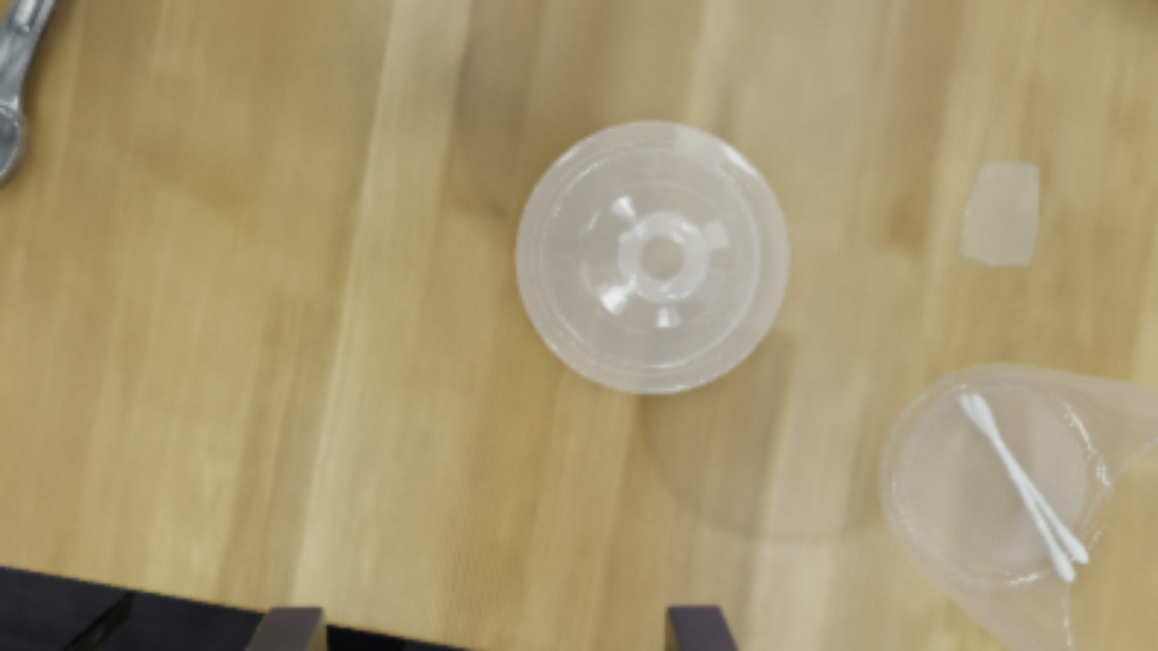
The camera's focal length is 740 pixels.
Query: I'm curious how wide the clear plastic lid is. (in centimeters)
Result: 9.3 cm
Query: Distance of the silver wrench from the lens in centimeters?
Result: 25.7 cm
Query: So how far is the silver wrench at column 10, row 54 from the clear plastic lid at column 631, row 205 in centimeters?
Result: 22.0 cm
